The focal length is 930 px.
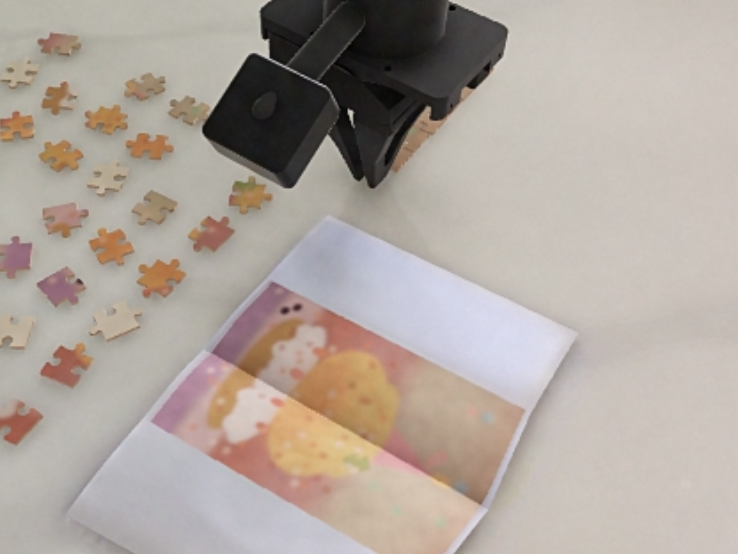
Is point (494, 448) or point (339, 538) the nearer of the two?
point (339, 538)

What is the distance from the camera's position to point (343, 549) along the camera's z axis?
0.371 meters

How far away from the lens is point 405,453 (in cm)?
40.7

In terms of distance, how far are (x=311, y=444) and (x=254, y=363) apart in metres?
0.053

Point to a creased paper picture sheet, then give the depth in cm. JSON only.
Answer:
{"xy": [339, 396], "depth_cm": 42.2}

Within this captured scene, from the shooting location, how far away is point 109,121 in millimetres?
534

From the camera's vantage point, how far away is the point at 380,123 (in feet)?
1.426

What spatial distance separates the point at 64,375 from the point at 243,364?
0.269ft

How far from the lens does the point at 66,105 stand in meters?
0.540

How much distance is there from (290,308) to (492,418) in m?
0.112

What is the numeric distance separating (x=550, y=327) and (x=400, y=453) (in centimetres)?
10.3

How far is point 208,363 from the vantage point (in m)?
0.432

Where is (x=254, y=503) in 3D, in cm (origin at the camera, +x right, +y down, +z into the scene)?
(-4.8, 9.4, 38.3)

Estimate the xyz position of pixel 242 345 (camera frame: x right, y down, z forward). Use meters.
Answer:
(-0.060, 0.032, 0.439)

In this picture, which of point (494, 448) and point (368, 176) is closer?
point (494, 448)

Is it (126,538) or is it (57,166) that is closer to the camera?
(126,538)

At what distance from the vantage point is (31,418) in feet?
1.343

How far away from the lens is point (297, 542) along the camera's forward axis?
0.372 metres
